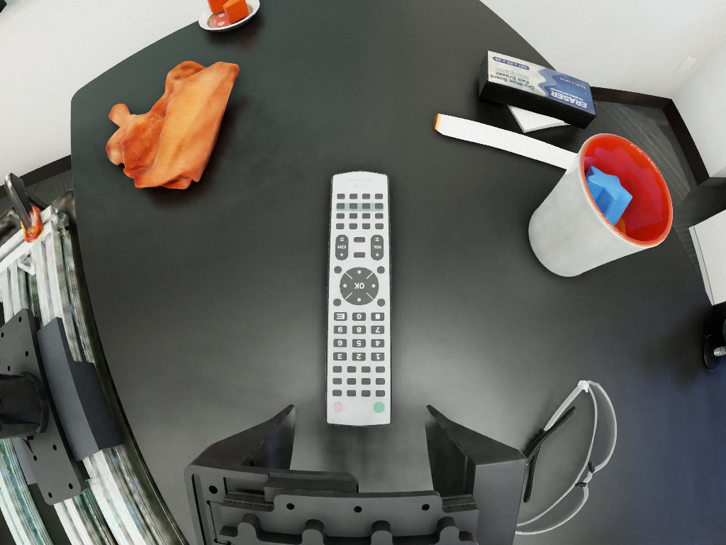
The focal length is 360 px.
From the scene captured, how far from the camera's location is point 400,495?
9.2cm

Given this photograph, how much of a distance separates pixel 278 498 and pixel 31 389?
323 millimetres

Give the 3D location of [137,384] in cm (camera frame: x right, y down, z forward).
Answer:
(-20.1, 9.9, 27.1)

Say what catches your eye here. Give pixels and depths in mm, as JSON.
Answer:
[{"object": "white mug", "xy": [578, 223], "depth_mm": 222}, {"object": "black clamp", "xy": [712, 360], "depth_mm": 265}, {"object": "orange cloth", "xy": [155, 135], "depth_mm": 318}, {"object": "remote control", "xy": [356, 337], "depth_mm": 264}, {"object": "clear safety glasses", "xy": [563, 509], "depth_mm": 227}, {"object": "eraser box", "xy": [558, 103], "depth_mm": 311}]

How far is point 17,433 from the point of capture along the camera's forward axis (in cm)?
20.1

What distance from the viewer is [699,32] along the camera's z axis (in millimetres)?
818

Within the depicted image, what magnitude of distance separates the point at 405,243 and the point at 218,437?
0.743 feet

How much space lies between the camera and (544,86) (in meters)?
0.31

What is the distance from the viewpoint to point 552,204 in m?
0.25

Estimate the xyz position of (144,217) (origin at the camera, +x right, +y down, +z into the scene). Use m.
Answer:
(-0.216, -0.054, 0.313)

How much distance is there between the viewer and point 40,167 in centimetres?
120.5

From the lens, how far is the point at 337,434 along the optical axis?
0.865 feet

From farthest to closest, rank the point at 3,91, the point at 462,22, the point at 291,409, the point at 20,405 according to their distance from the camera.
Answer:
the point at 3,91 → the point at 462,22 → the point at 20,405 → the point at 291,409

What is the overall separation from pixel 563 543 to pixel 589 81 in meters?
1.71

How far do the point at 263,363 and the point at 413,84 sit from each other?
316 mm

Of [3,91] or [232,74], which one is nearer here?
[232,74]

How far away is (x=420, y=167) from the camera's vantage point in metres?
0.33
